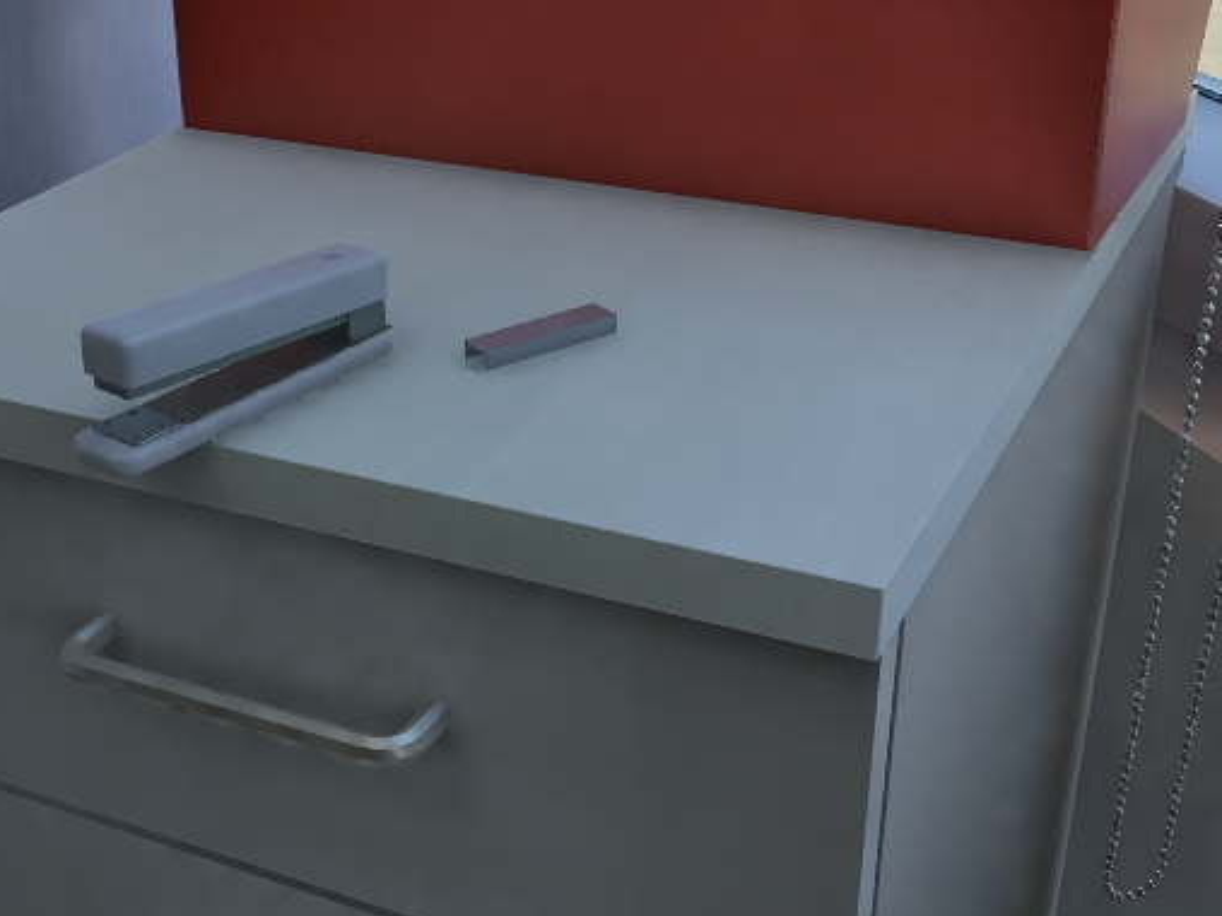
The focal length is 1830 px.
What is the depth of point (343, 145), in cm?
78.3
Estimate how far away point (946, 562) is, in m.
0.527
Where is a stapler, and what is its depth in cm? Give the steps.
Position in the image: (285, 316)
Opposite edges: (207, 284), (250, 419)
Size in pixels = √((250 − 207)² + (419 − 284)²) = 142 px
Physical size ≈ 4.2 cm
Depth = focal length × physical size ÷ size in pixels = 1830 × 4.2 ÷ 142 = 54.1 cm
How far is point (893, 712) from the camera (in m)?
0.510
